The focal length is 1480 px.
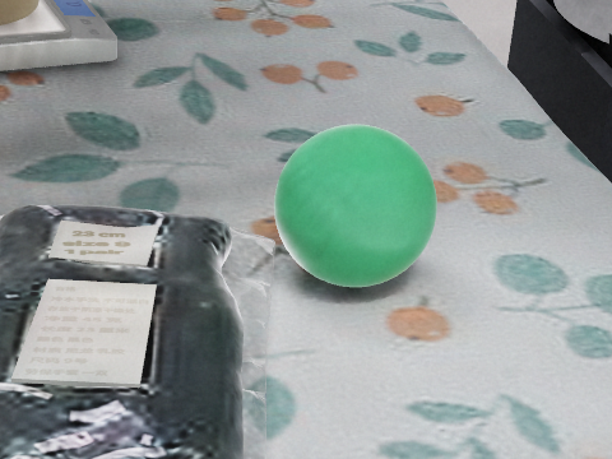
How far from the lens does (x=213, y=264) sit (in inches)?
21.41

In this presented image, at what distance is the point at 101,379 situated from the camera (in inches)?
18.55

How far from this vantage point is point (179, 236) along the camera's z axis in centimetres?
55.4

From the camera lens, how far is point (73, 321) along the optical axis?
498 millimetres

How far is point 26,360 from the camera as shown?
0.477 metres

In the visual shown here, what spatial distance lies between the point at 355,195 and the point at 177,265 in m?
0.069

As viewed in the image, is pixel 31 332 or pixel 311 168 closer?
pixel 31 332

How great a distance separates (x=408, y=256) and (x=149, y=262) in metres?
0.096

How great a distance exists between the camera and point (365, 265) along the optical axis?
544 millimetres

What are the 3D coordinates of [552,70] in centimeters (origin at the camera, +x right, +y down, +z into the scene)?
(13.9, -8.9, 83.5)

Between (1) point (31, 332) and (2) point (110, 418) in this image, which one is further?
(1) point (31, 332)

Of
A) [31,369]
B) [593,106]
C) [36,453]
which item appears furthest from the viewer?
[593,106]

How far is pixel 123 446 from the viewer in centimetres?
44.6

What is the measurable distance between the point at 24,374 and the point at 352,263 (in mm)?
133

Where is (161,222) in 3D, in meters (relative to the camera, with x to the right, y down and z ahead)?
(-0.055, -0.003, 0.564)

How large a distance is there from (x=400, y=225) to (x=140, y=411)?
13.0 centimetres

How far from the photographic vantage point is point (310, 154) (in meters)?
0.547
